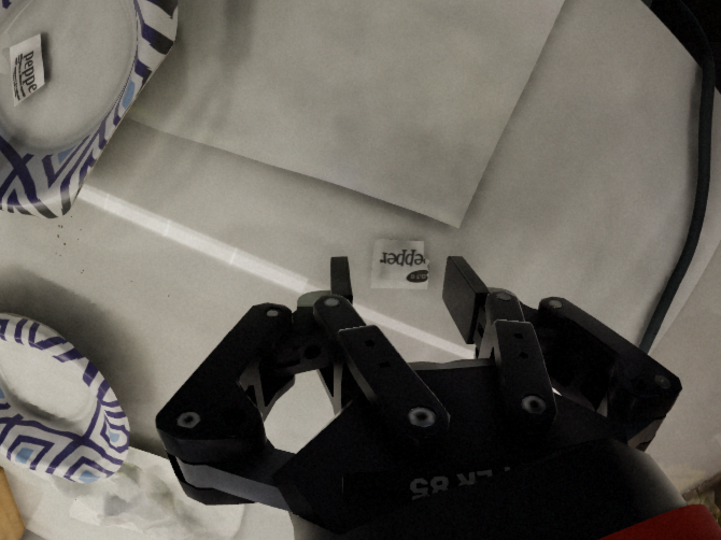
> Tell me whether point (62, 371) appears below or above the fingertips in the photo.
Below
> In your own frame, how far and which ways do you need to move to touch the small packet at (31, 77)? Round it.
Left 17 cm, up 10 cm, forward 1 cm
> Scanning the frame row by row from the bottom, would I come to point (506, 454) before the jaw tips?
Yes
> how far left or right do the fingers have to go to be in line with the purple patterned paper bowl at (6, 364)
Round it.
Left 26 cm
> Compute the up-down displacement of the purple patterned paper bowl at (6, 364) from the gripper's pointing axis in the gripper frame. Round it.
Down 8 cm
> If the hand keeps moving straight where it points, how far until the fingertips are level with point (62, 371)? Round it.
Roughly 2 cm
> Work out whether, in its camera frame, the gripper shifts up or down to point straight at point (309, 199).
Up
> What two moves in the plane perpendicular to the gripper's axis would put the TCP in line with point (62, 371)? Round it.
Left 21 cm, down 8 cm
